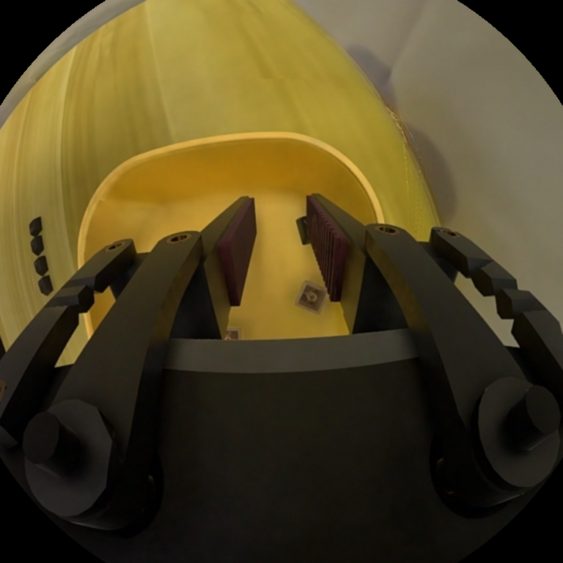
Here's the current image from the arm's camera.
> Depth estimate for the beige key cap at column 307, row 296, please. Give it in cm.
15 cm
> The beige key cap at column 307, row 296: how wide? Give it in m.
0.02 m
